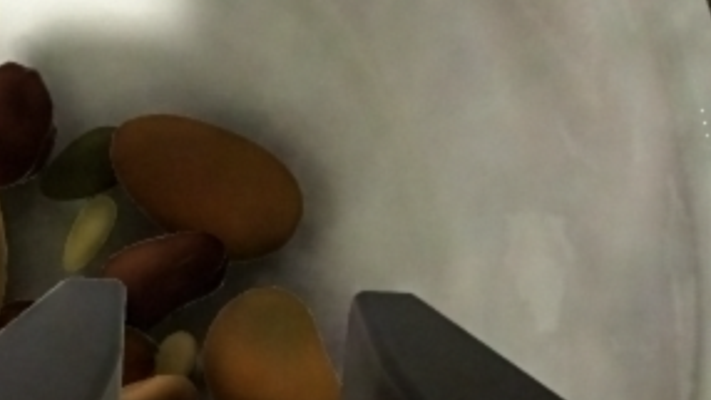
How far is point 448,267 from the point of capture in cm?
16.6

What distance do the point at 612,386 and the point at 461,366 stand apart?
0.160 ft

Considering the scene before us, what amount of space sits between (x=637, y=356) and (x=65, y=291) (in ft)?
0.180

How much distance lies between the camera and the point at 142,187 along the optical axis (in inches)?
6.69

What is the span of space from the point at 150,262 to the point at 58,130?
0.062ft

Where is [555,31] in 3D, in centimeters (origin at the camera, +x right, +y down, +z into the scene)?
(1.7, -1.5, 14.3)

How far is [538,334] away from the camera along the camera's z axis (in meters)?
0.154

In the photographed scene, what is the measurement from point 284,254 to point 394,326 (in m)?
0.073

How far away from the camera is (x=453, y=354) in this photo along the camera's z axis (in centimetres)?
9.8

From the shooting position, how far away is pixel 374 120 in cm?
16.9

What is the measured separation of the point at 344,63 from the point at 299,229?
19 mm

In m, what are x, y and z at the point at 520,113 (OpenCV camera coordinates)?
(0.015, -0.008, 0.152)

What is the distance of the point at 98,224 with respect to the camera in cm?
17.0

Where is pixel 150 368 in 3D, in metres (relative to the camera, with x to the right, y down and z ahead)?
(-0.021, 0.018, 0.169)

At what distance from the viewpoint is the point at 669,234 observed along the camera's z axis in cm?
13.4

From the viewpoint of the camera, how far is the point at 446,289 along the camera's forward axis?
0.546ft

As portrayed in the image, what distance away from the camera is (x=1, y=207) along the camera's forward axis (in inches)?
6.88
